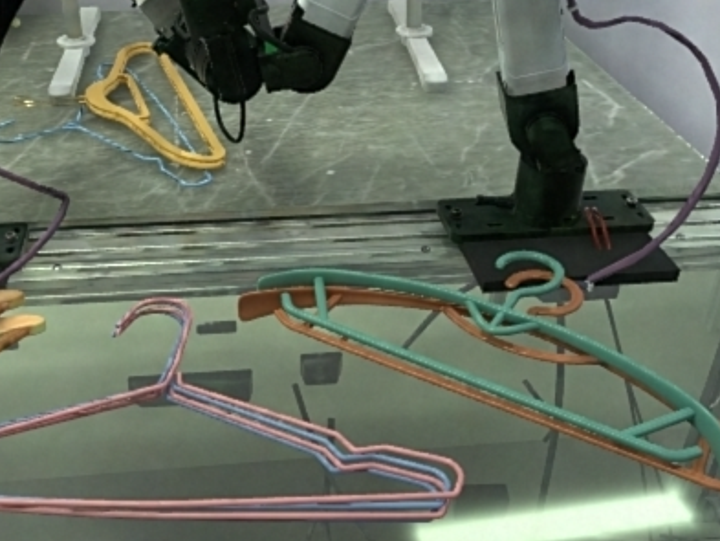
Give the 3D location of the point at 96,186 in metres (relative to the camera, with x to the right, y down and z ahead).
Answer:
(-0.289, -0.092, 0.929)

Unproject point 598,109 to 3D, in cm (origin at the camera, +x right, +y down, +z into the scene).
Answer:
(30.3, -20.8, 115.4)

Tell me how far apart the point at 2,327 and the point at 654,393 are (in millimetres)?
513

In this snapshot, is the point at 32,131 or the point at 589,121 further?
the point at 589,121

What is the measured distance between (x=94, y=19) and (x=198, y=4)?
2.229 ft

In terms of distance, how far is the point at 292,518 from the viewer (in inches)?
21.95

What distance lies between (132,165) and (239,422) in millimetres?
448

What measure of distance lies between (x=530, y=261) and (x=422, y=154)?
9.82 inches

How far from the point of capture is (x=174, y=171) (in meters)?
0.965

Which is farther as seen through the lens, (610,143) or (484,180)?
(610,143)

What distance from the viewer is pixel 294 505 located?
22.04 inches

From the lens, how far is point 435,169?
99.4 cm

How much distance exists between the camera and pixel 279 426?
0.619 meters

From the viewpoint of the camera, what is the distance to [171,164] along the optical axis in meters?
0.980

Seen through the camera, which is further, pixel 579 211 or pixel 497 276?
pixel 579 211

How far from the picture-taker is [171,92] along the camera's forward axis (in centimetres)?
115.3

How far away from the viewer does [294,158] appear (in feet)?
3.292
